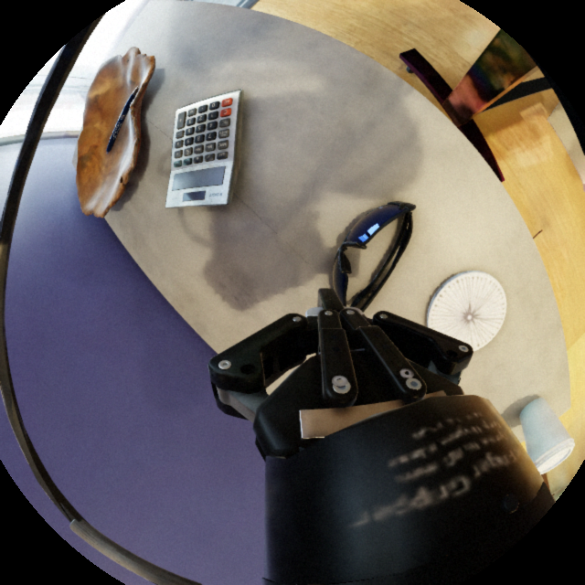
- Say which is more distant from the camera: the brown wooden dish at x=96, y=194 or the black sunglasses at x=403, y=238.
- the brown wooden dish
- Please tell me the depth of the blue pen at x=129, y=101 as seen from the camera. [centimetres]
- 20.1 centimeters
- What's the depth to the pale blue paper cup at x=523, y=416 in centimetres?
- 20.8 centimeters
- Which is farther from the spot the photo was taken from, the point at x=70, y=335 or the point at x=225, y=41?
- the point at x=70, y=335
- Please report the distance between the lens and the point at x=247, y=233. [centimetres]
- 26.2 centimeters
